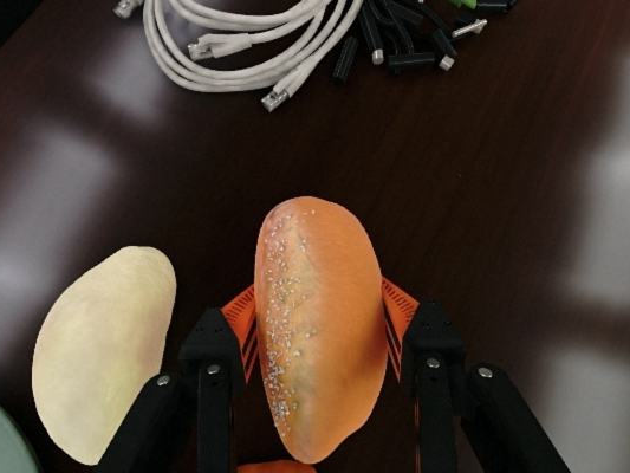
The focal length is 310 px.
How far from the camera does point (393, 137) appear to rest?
0.851 feet

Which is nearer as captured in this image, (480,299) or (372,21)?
(480,299)

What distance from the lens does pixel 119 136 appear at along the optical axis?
0.26m

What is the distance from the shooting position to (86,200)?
0.24 metres

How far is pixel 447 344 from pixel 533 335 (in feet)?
0.45

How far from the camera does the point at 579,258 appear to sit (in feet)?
0.78

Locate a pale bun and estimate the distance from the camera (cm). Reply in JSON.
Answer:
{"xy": [90, 357], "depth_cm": 16.7}

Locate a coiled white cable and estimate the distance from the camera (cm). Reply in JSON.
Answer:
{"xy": [288, 82], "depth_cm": 25.2}

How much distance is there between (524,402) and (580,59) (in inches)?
12.43

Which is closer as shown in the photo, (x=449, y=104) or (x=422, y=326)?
(x=422, y=326)

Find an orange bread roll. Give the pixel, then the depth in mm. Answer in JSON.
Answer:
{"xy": [298, 244], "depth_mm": 162}

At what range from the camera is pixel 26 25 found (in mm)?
284

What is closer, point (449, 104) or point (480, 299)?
point (480, 299)

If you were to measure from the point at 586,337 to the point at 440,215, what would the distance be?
130 millimetres

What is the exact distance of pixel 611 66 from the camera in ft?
0.91

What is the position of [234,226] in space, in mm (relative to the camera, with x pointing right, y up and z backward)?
(-62, 8, -241)

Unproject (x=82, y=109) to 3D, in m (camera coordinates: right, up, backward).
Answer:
(-0.198, 0.108, -0.264)

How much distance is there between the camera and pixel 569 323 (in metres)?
0.23

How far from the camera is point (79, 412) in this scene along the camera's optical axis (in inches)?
6.57

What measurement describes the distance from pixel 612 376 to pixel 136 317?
313 mm
